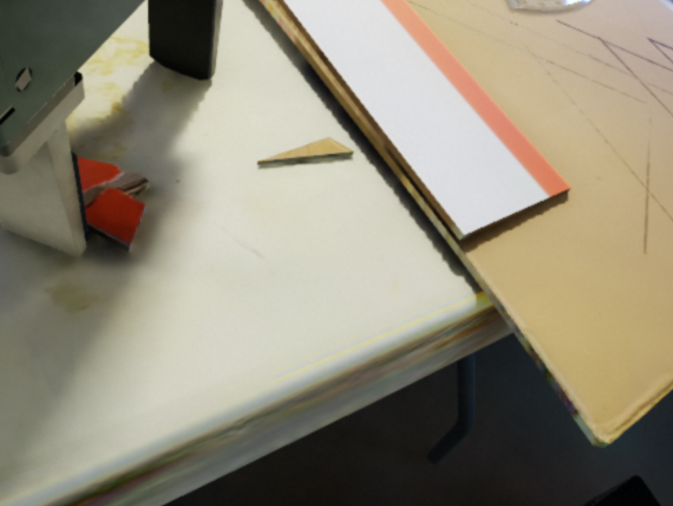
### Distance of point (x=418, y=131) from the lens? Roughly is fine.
approx. 26 centimeters

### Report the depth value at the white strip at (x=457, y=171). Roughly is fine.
approx. 25 centimeters

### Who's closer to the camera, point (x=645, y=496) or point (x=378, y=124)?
point (x=378, y=124)

